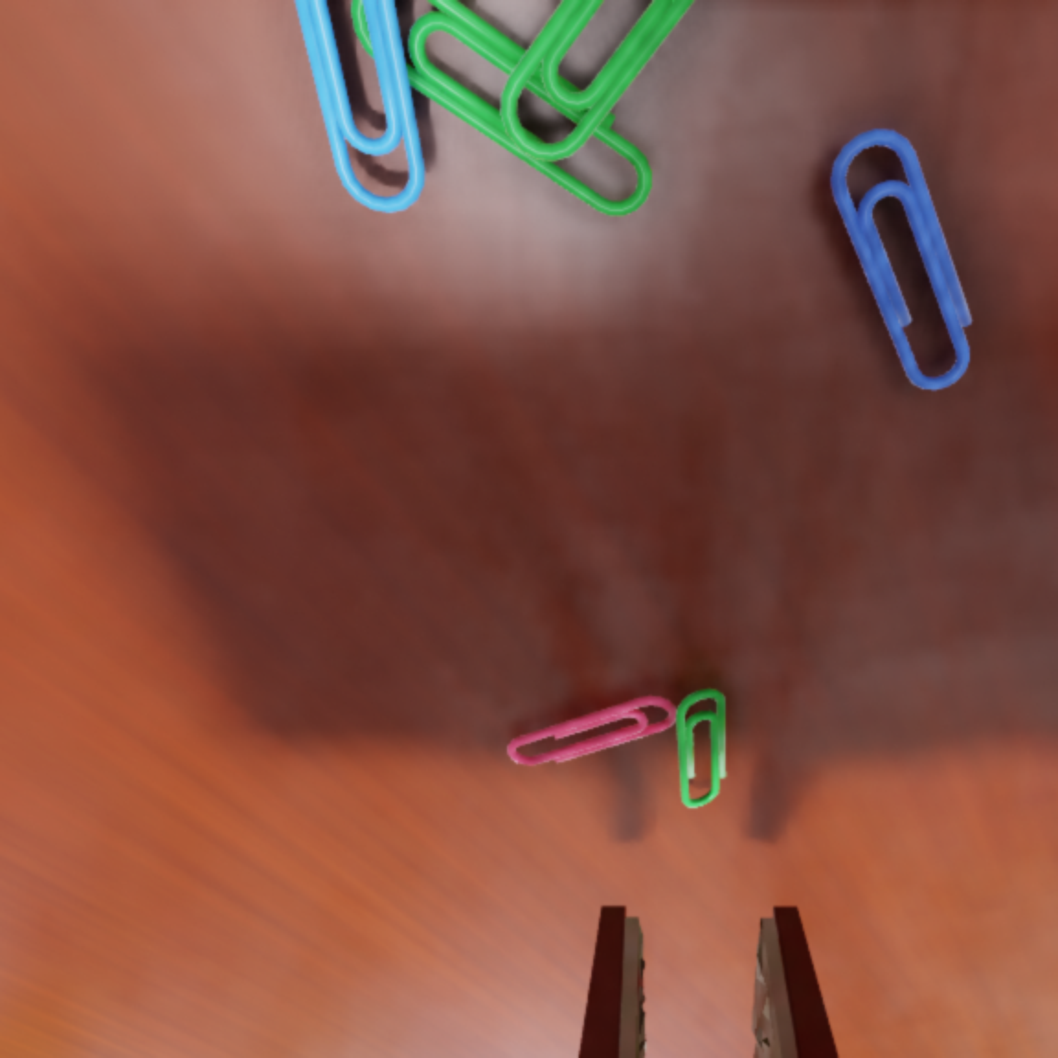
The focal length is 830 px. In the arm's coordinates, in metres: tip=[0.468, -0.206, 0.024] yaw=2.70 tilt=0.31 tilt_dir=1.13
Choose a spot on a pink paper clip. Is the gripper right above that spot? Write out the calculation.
Pink paper clip: pixel (640, 702)
Spot straight below the gripper: (692, 819)
Offset right in the image ≈ -0.008 m
Offset up in the image ≈ 0.036 m
Image right, in the arm's axes = (cos(yaw), sin(yaw)) = (cos(2.70), sin(2.70)) = (-0.904, 0.427)
Image up, in the arm's axes = (-sin(yaw), cos(yaw)) = (-0.427, -0.904)
Move = offset right × image right + offset up × image up = -0.008 × (-0.904, 0.427) + 0.036 × (-0.427, -0.904) = (-0.008, -0.036) m
Goal = tip + move = (0.468, -0.206) + (-0.008, -0.036) = (0.460, -0.242) m
Length of the move = √((-0.008)² + (-0.036)²) = 0.037 m
Lined up (within 0.02 m)? 0.037 ≥ 0.02, so no
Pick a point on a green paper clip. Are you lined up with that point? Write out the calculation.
Green paper clip: pixel (684, 735)
Spot straight below the gripper: (692, 819)
Offset right in the image ≈ -0.002 m
Offset up in the image ≈ 0.030 m
Image right, in the arm's axes = (cos(yaw), sin(yaw)) = (cos(2.70), sin(2.70)) = (-0.904, 0.427)
Image up, in the arm's axes = (-sin(yaw), cos(yaw)) = (-0.427, -0.904)
Move = offset right × image right + offset up × image up = -0.002 × (-0.904, 0.427) + 0.030 × (-0.427, -0.904) = (-0.011, -0.028) m
Goal = tip + move = (0.468, -0.206) + (-0.011, -0.028) = (0.457, -0.234) m
Length of the move = √((-0.011)² + (-0.028)²) = 0.030 m
Lined up (within 0.02 m)? 0.030 ≥ 0.02, so no
